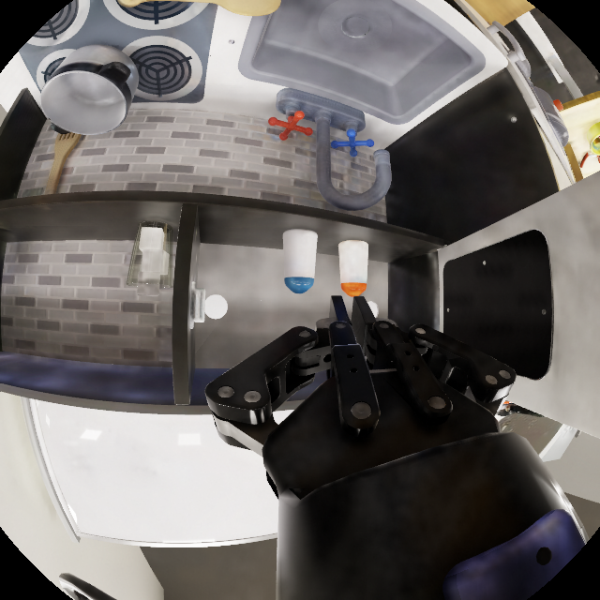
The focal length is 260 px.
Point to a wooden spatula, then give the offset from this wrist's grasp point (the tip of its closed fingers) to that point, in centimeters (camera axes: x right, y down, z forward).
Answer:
(62, 142), offset (-36.6, -23.0, 3.6)

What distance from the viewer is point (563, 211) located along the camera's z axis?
9.5cm

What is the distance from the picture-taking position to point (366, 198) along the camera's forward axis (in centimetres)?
26.1

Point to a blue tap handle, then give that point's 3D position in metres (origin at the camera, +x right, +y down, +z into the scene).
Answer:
(336,143), at (0.049, -0.212, 0.306)

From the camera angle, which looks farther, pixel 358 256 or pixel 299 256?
pixel 358 256

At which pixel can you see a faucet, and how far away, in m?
(386, 174), 0.255 m

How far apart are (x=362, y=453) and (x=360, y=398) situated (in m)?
0.017

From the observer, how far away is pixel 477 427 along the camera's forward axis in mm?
64

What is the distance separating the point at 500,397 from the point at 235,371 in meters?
0.109

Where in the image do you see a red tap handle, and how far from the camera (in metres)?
[290,123], 0.267 metres

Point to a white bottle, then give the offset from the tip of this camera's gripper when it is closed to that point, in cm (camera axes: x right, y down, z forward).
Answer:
[354,252], offset (2.9, -5.7, 10.0)

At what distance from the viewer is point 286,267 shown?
0.243 meters

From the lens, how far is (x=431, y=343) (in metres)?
0.110

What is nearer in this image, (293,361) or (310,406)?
(310,406)

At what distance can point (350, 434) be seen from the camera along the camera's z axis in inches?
2.62

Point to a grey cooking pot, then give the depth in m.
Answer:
(89, 96), 0.191 m

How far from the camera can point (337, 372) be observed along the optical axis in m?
0.087

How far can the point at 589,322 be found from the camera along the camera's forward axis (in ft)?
0.264

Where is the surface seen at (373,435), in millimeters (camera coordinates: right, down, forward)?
(21, 40, 67)

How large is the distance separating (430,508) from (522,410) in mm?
494

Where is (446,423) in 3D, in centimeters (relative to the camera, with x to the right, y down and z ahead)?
(4.7, 4.0, 6.8)

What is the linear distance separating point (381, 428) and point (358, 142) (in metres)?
0.347
